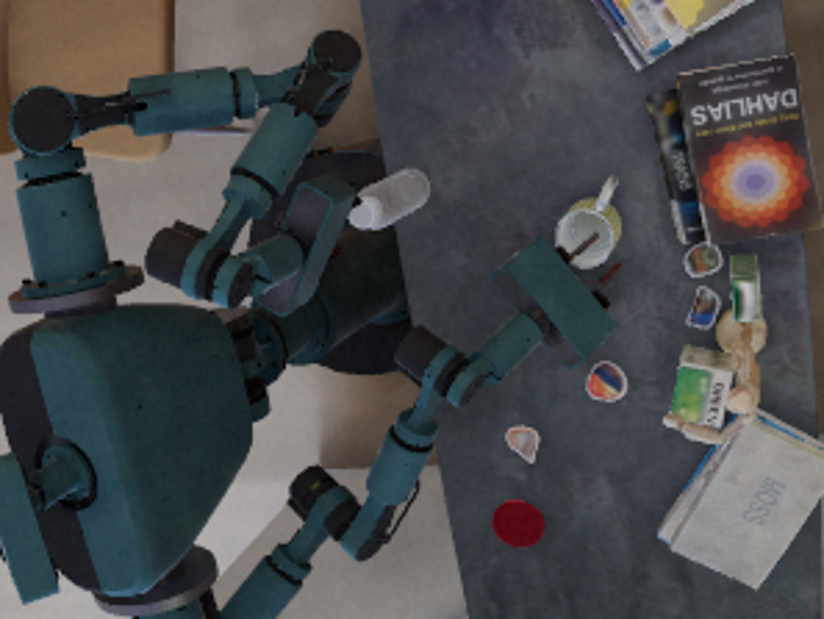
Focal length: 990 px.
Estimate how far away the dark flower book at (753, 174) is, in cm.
130.1
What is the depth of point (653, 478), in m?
1.439
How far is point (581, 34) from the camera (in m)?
1.344
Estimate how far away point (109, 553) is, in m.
1.023
